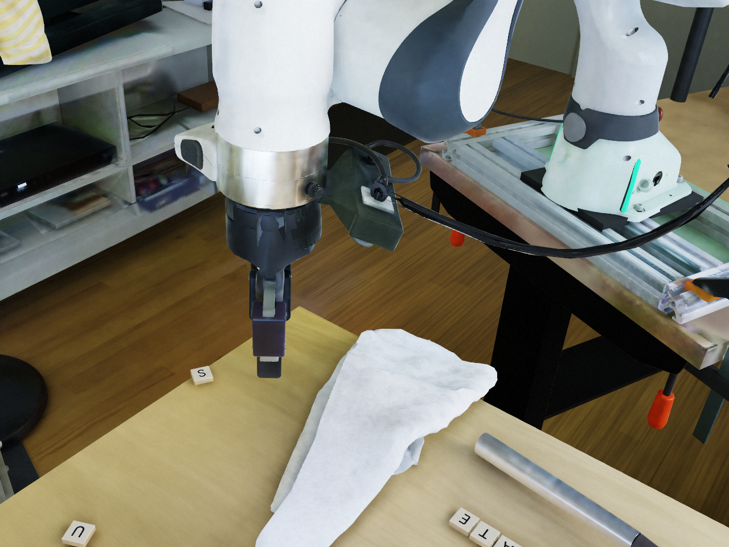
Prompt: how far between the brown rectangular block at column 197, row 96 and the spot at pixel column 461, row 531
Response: 2.10 m

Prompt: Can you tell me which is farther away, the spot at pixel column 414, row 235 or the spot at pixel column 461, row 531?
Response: the spot at pixel column 414, row 235

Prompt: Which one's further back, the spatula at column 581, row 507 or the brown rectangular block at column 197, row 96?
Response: the brown rectangular block

